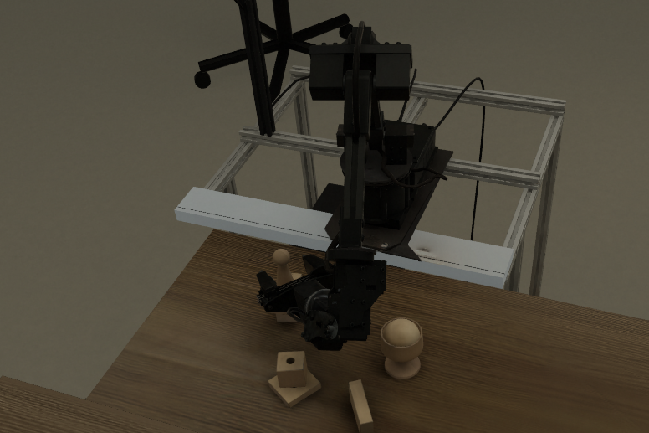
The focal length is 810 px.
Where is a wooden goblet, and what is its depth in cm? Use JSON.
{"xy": [401, 365], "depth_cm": 93.7}
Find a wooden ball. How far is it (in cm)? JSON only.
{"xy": [400, 329], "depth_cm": 89.9}
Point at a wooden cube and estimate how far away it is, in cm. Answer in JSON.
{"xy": [296, 369], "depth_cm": 90.8}
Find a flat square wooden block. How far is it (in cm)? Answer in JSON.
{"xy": [298, 395], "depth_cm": 92.0}
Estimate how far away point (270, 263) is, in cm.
109.9
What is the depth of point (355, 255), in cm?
80.3
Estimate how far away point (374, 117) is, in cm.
100.3
